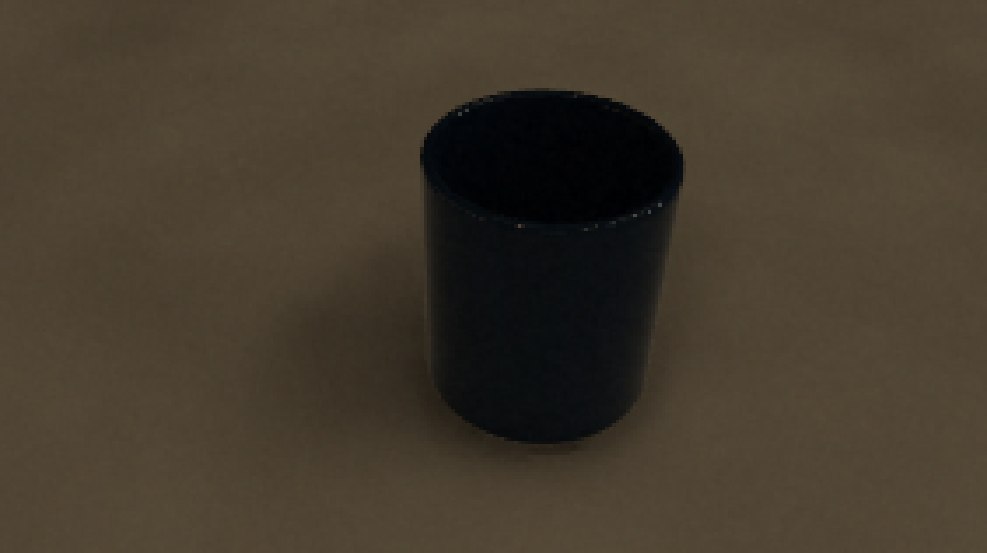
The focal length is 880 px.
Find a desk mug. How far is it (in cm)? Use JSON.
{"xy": [540, 166], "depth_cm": 31.5}
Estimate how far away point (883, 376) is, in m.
0.322
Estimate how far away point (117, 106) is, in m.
0.486
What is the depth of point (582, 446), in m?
0.298
